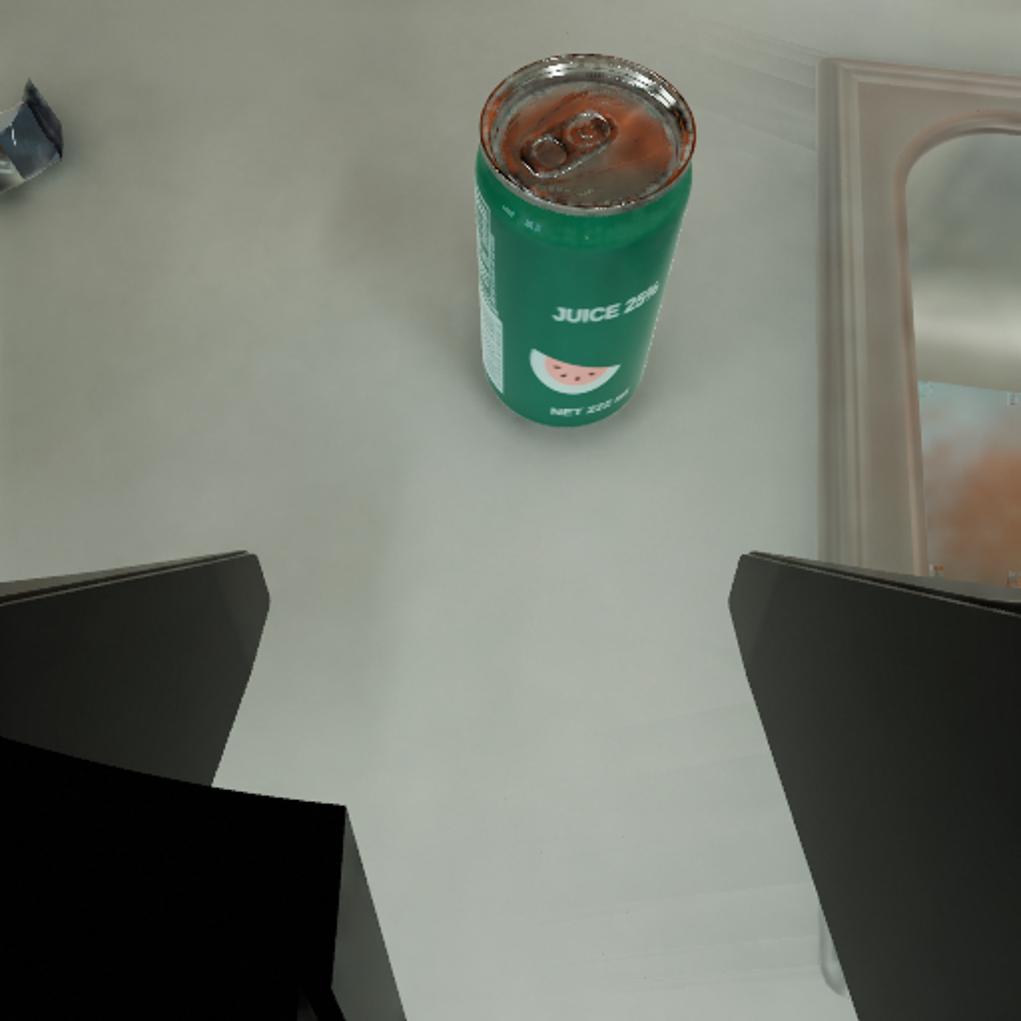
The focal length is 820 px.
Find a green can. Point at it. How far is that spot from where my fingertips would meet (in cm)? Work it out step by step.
Where the fingertips would meet: pixel (498, 574), depth: about 12.9 cm
Green can: pixel (557, 278), depth: about 21.2 cm
Forward = object depth - fingertip depth = 21.2 - 12.9 = 8.3 cm
Right of the fingertips: about 1.4 cm
Down from the fingertips: about -7.0 cm
Total distance = sqrt(forward^2 + right^2 + down^2) = sqrt(8.3^2 + 1.4^2 + (-7.0)^2) = 10.9 cm
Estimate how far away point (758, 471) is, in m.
0.28
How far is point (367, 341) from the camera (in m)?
0.30
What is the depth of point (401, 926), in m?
0.22
